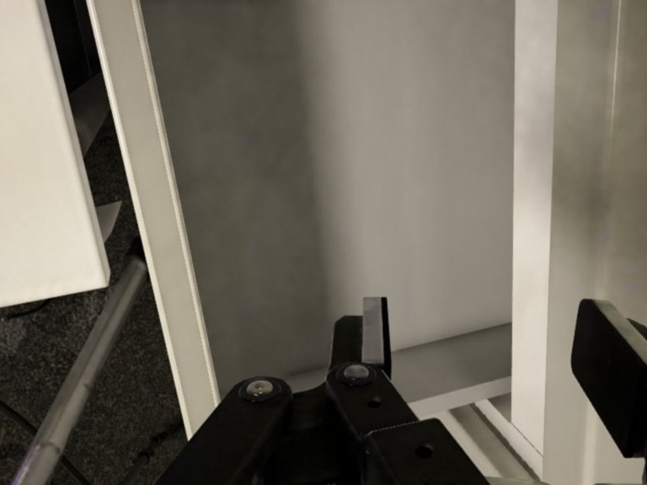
**Question:** Judging by depth only, is the point at <97, 284> nearer to the viewer than the point at <243, 438>?
**Answer:** No.

**Question:** I'd like to know which is nearer the camera: the point at <300, 186> or the point at <1, 45>.
**Answer:** The point at <1, 45> is closer to the camera.

**Question:** Need depth of the point at <393, 44> from the camera.
**Answer:** It's 384 mm away.

